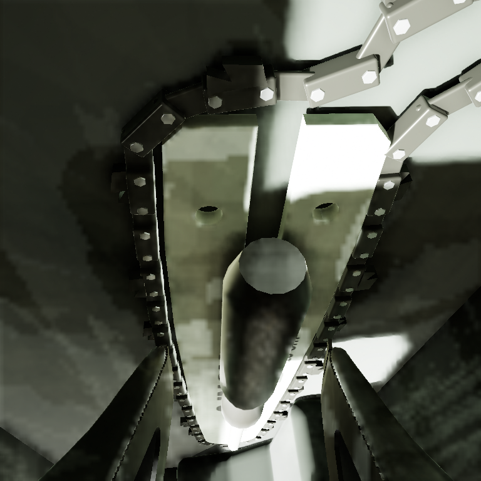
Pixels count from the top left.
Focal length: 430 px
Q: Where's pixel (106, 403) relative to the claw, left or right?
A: Left.
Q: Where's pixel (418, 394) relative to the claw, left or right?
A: Right.
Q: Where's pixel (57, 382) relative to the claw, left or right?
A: Left.
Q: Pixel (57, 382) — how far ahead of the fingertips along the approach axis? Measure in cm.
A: About 0.9 centimetres.
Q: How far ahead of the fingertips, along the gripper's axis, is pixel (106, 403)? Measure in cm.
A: About 1.8 centimetres.
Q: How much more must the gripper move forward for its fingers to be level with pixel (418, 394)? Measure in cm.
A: About 1.4 centimetres.
